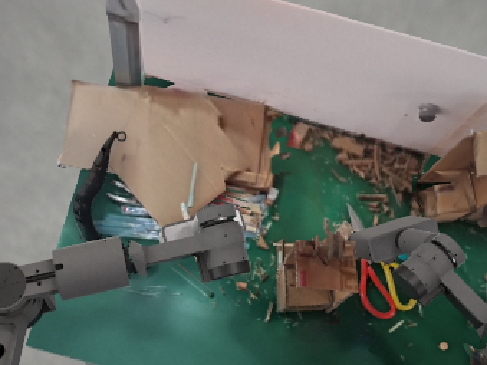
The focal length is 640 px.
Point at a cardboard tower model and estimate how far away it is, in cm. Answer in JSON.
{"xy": [319, 278], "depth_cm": 106.9}
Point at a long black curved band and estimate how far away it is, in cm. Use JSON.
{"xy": [88, 197], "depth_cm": 127.3}
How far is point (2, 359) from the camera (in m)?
0.86
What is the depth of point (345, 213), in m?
1.35
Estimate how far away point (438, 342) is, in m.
1.27
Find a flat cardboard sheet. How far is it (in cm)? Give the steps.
Position in the image: (167, 148)
Edges: (139, 103), (212, 200)
Size in the image = √((212 - 139)² + (200 - 103)²) = 121 px
Real size ≈ 26.7 cm
Depth = focal length · real size / size in the image = 640 · 26.7 / 121 = 141.2 cm
